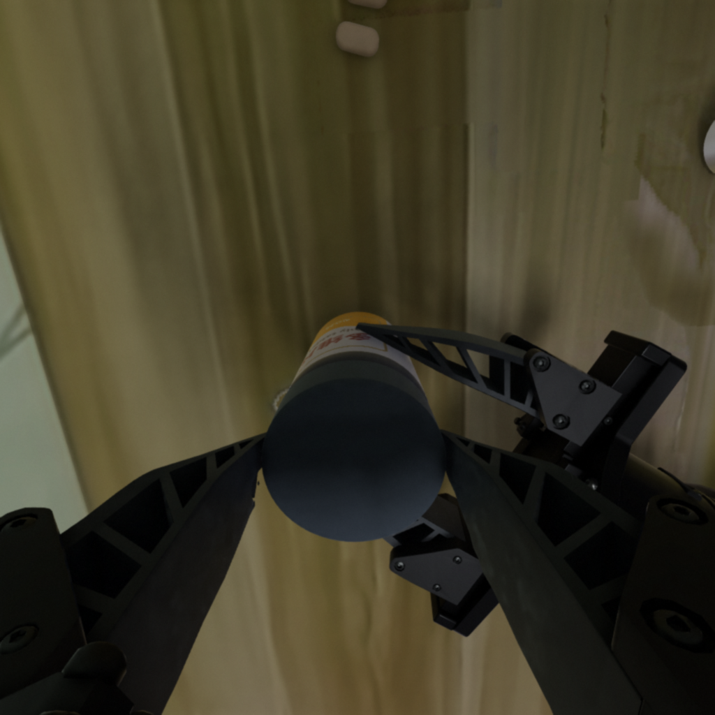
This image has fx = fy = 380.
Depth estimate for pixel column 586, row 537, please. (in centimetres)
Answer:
6.1 cm
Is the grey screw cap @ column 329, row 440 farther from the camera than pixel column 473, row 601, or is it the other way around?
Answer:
Pixel column 473, row 601
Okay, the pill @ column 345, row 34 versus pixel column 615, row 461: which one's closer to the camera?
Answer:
Pixel column 615, row 461
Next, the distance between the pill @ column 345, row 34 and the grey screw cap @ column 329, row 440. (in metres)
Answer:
0.173 m
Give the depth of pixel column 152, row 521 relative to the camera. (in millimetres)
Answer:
78 mm
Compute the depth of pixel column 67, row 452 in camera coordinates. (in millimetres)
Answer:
231 mm
